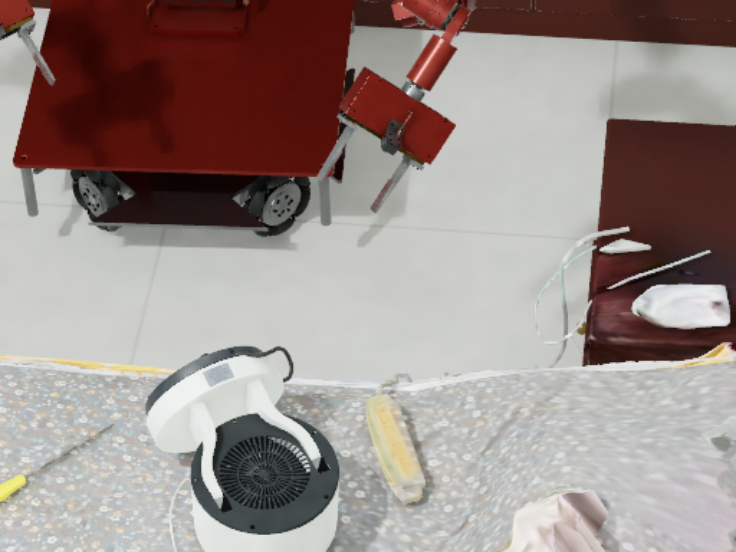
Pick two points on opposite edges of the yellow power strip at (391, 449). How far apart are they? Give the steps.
Actual size ≈ 5.3 cm
Edges: (376, 454), (412, 443)
Size in the image = √((412 - 376)² + (454 - 443)²) = 38 px
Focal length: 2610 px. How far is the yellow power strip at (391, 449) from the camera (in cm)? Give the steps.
Depth = focal length × actual size / size in the image = 2610 × 5.3 / 38 = 364.0 cm
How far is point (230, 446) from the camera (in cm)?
360.1
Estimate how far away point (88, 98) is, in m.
4.681
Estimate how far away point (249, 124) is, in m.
4.620
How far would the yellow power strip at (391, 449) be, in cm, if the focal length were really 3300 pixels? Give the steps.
Depth = focal length × actual size / size in the image = 3300 × 5.3 / 38 = 460.3 cm
